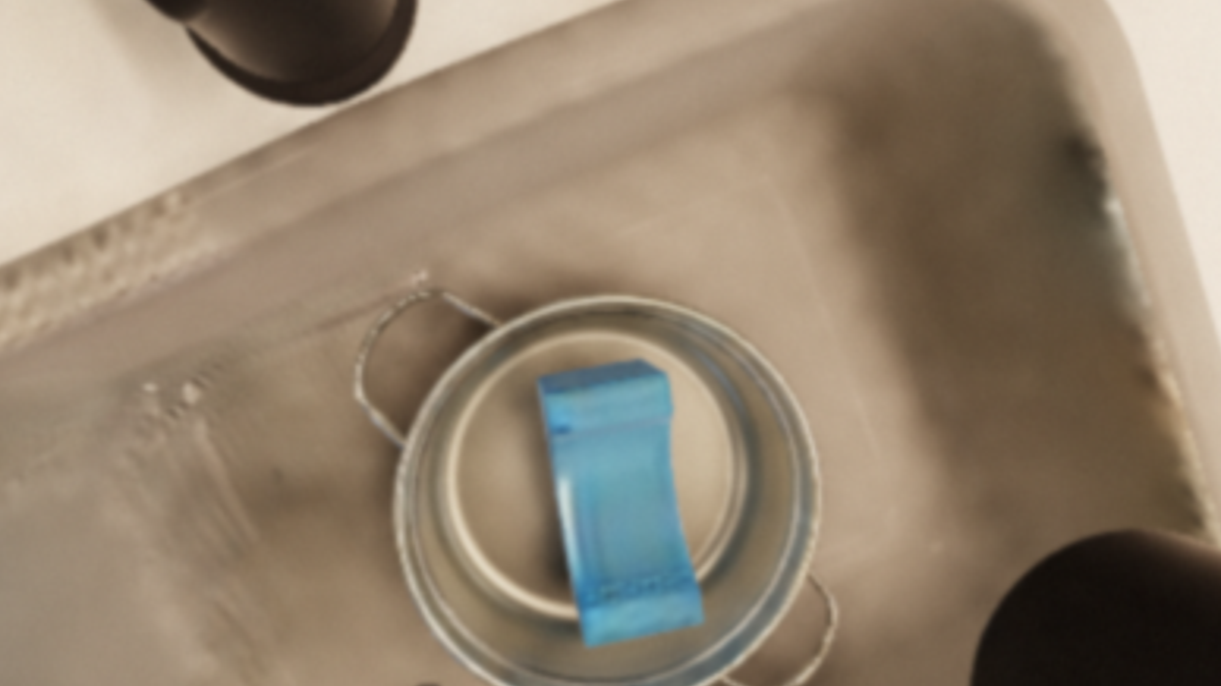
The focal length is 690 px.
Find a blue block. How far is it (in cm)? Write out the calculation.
Position in the image: (596, 410)
Opposite edges: (600, 365), (645, 635)
Size in the image = sqrt((645 - 600)^2 + (635 - 365)^2) = 274 px
Actual size ≈ 6.5 cm
Depth = focal length * actual size / size in the image = 690 * 6.5 / 274 = 16.4 cm
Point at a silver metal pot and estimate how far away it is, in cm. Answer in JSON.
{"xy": [479, 520], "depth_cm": 18.6}
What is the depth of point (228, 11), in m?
0.077
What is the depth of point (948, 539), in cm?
19.4
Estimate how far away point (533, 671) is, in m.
0.167
